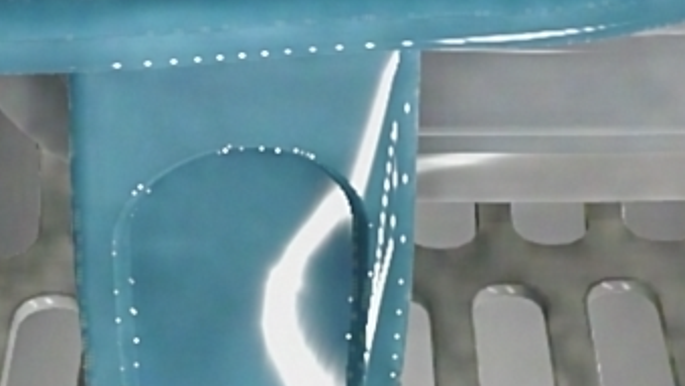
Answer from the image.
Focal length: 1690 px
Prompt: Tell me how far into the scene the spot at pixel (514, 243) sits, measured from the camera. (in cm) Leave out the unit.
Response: 22.7

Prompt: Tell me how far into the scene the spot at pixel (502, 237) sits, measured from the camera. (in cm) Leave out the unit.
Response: 22.7

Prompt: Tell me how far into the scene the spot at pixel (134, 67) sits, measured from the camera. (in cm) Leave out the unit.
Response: 11.7

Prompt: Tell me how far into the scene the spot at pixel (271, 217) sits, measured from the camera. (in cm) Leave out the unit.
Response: 12.8

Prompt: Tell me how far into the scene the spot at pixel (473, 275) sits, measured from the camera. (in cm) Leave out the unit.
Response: 22.3

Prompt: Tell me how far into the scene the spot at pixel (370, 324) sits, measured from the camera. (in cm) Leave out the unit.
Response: 13.5

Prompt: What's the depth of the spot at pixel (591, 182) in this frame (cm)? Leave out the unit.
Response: 13.6

